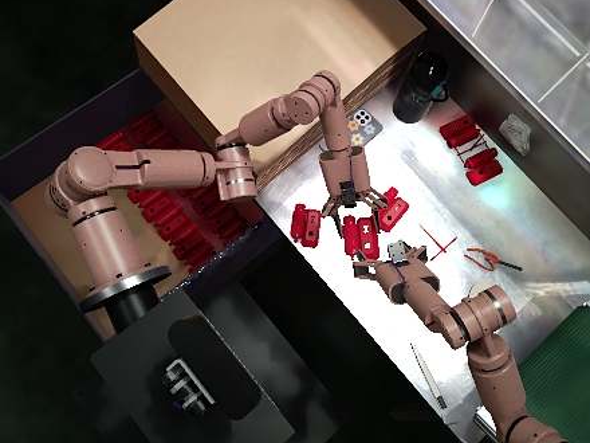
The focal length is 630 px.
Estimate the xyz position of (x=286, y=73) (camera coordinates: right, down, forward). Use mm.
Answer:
(-20, -335, 1423)

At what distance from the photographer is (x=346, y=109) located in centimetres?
150.7

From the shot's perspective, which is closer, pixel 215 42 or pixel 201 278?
pixel 215 42

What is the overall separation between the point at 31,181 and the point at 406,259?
1145 mm

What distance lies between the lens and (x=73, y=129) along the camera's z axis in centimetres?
168.5

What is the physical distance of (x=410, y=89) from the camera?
1.451m

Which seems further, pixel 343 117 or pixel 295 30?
pixel 295 30

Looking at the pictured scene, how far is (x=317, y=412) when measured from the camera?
1.839 metres

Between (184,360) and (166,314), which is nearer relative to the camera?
(184,360)

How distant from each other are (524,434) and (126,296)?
0.676 m

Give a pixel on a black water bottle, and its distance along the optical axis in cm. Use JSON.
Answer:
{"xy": [425, 67], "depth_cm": 139.5}

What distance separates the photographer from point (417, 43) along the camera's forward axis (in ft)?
4.972

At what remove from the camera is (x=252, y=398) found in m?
0.831

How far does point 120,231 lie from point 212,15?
623mm

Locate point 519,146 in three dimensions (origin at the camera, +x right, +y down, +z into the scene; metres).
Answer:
(0.529, -0.175, 1.489)

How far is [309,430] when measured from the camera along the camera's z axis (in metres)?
1.823

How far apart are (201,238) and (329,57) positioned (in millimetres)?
625

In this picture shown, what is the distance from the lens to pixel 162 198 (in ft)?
5.823
